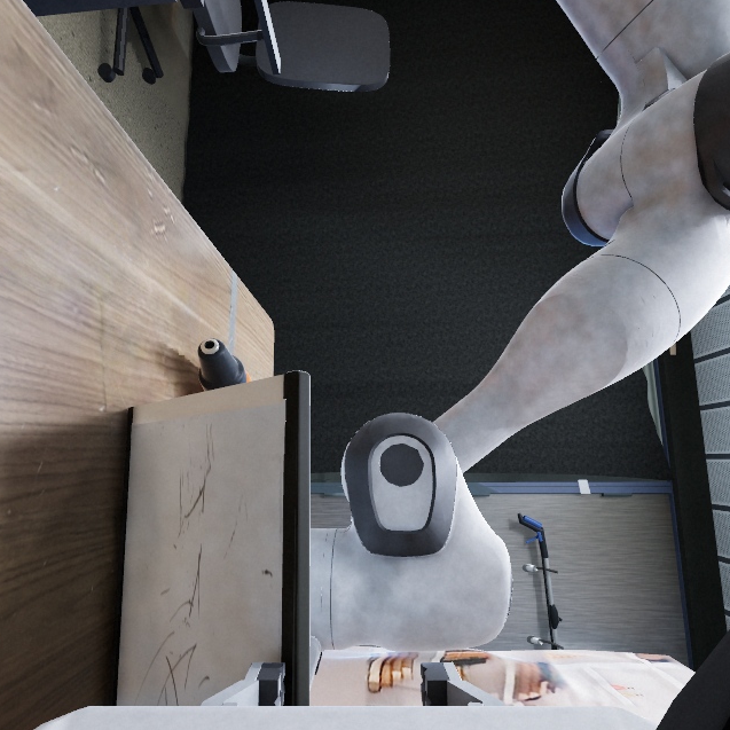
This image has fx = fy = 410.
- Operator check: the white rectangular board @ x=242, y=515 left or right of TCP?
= left
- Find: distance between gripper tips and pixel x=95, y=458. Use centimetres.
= 23.7
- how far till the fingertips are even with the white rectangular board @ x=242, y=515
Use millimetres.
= 26
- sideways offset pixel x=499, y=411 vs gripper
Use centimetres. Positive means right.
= 15.2
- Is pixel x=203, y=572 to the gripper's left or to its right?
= left
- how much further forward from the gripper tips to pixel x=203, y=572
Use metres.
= 0.051
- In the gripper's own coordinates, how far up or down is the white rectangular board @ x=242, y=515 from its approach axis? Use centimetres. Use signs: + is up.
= 6.9
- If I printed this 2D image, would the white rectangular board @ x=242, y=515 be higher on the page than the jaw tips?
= yes
